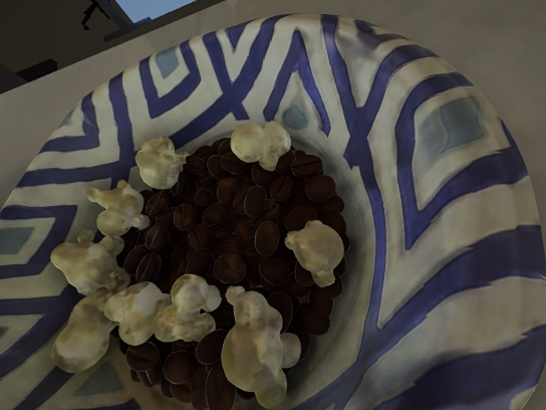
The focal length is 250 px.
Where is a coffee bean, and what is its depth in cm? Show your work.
Pixel: (253, 202)
Endpoints: (249, 215), (259, 186)
Apparent size = sqrt((259 - 249)**2 + (215 - 186)**2) = 31 px
Actual size ~ 1.0 cm
Depth = focal length * actual size / apparent size = 250 * 1.0 / 31 = 8.1 cm
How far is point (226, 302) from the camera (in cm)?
7.6
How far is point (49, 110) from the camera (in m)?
0.205
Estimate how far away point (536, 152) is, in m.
0.070
